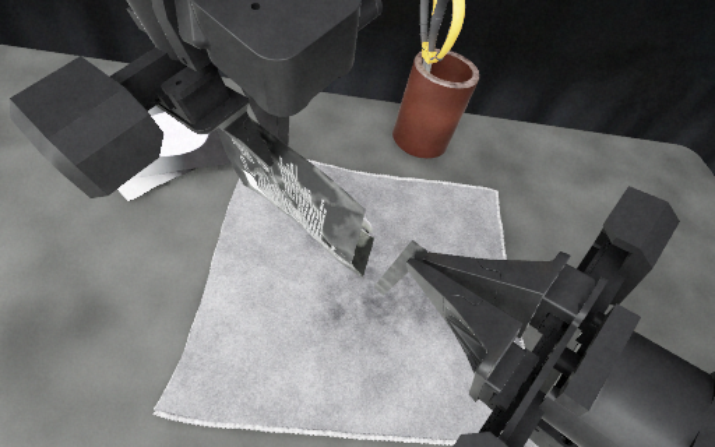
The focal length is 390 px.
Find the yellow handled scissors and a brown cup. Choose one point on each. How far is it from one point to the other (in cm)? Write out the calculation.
Yellow handled scissors: pixel (437, 11), depth: about 40.8 cm
Brown cup: pixel (446, 102), depth: about 46.3 cm
Offset in the image plane: about 8.0 cm
Depth offset = 46.3 - 40.8 = 5.5 cm
Straight-line distance = sqrt(offset in the image plane^2 + depth offset^2) = sqrt(8.0^2 + 5.5^2) = 9.7 cm
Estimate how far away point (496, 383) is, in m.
0.173
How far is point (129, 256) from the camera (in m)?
0.377
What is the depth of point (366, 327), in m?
0.372
